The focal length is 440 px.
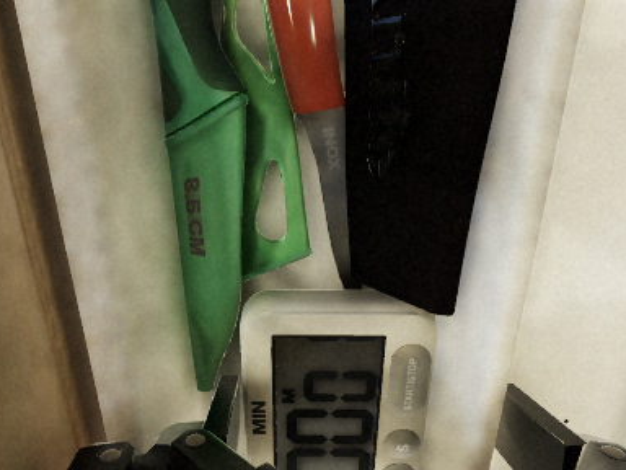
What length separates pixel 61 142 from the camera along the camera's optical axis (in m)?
0.085

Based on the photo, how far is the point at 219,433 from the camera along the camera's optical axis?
0.111 meters

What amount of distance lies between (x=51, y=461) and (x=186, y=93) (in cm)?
9.8

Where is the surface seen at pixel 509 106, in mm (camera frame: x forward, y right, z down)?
(93, 40, -26)

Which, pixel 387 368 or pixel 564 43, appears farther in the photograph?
pixel 387 368

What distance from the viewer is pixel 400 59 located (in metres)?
0.106

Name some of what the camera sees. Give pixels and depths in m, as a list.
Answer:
- green utensil [202,154]: 0.120 m
- red handled paring knife [326,115]: 0.122 m
- black sheath [401,146]: 0.114 m

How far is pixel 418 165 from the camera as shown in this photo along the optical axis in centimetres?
11.2

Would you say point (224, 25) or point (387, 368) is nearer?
point (224, 25)

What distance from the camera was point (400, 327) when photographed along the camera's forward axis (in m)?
0.130

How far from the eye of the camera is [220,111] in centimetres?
11.4

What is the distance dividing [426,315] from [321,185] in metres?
0.049

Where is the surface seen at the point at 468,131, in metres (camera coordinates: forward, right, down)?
(0.100, 0.034, -0.023)

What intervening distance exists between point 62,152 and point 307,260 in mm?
80

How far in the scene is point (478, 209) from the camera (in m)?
0.107

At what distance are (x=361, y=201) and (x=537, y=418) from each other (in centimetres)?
8.0

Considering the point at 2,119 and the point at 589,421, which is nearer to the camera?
the point at 2,119

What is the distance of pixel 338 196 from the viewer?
0.131 meters
